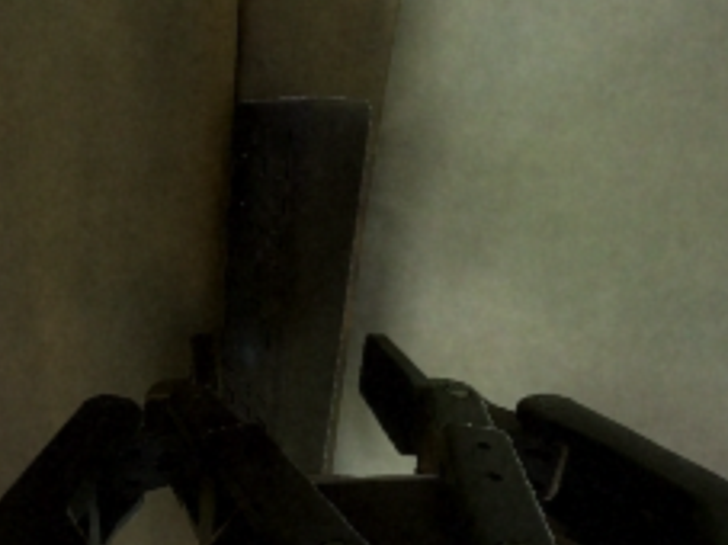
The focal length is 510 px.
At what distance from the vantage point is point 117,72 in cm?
12.0

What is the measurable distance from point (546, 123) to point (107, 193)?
0.456ft

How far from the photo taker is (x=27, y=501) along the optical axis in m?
0.068

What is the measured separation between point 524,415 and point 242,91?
0.138 meters

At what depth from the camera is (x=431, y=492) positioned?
0.098 meters

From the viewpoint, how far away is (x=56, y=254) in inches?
4.93

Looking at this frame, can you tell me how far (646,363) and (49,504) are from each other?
0.165m

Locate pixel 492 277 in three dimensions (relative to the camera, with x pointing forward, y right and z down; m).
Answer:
(0.210, 0.038, 0.003)

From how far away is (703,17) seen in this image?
0.166 meters

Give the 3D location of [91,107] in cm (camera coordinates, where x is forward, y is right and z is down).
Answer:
(11.9, -7.1, -4.3)

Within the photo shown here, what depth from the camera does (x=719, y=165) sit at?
16.6 cm

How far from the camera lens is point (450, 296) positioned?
22.3cm

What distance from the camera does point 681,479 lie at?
0.373 ft

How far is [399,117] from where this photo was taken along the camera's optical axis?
9.19 inches

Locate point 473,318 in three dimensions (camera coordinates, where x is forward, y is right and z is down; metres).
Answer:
(0.216, 0.033, 0.019)
